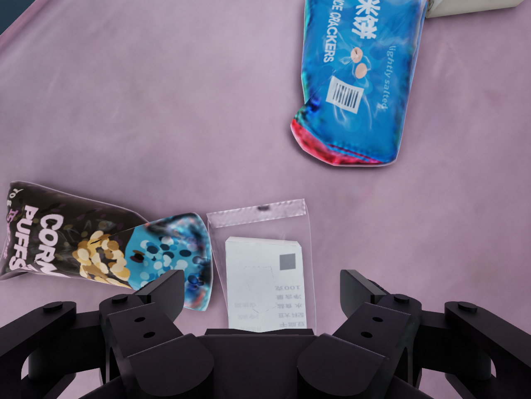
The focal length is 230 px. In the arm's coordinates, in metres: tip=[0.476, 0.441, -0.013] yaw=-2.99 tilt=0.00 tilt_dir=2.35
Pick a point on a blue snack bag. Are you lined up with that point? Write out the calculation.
Blue snack bag: pixel (380, 46)
Going straight down, the gripper lands at: (263, 253)
Offset right in the image ≈ 0.100 m
Offset up in the image ≈ 0.177 m
Image right, in the arm's axes = (cos(yaw), sin(yaw)) = (cos(-2.99), sin(-2.99)) = (-0.989, -0.151)
Image up, in the arm's axes = (-sin(yaw), cos(yaw)) = (0.151, -0.989)
Move = offset right × image right + offset up × image up = 0.100 × (-0.989, -0.151) + 0.177 × (0.151, -0.989) = (-0.072, -0.190) m
New position = tip + move = (0.476, 0.441) + (-0.072, -0.190) = (0.404, 0.251) m
Length of the move = √((-0.072)² + (-0.190)²) = 0.203 m
Lined up (within 0.02 m)? 0.203 ≥ 0.02, so no
